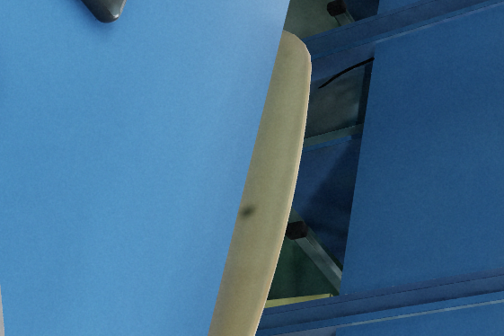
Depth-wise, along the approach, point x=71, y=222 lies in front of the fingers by 39.7 cm.
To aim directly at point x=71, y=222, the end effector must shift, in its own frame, down.
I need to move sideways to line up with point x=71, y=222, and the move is 12.1 cm left.
